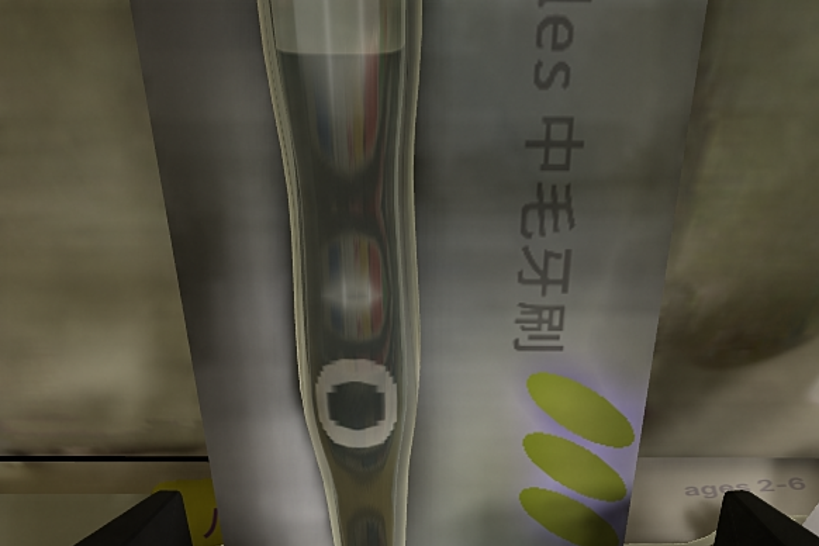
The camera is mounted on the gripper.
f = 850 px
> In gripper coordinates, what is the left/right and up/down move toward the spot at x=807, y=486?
0.087 m right and 0.059 m down
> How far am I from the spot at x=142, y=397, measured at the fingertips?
0.104 m
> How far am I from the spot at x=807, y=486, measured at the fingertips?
0.132 m
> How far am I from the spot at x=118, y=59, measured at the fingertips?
0.080 m
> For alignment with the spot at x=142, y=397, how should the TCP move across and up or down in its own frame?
0.069 m left and 0.029 m down
